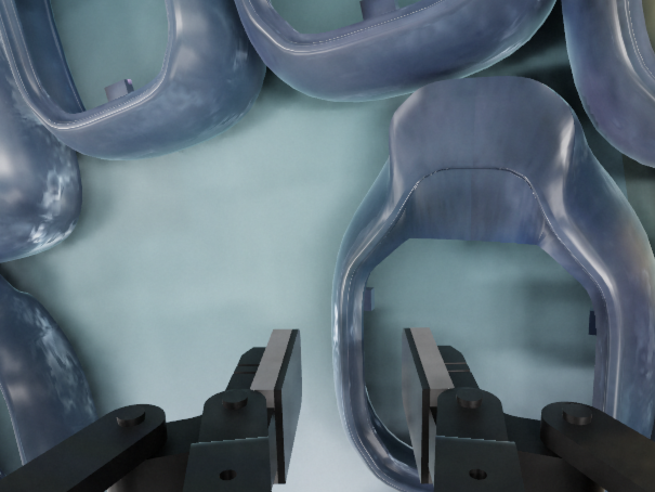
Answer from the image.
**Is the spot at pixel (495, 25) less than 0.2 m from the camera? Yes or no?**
yes

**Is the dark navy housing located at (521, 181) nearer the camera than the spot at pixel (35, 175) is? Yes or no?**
yes

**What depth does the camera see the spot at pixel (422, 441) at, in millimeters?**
roughly 122 mm

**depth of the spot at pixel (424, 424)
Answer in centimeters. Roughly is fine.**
roughly 12 cm

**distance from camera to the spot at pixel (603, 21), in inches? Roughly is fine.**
roughly 5 in

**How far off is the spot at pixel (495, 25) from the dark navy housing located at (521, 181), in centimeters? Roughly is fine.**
roughly 4 cm

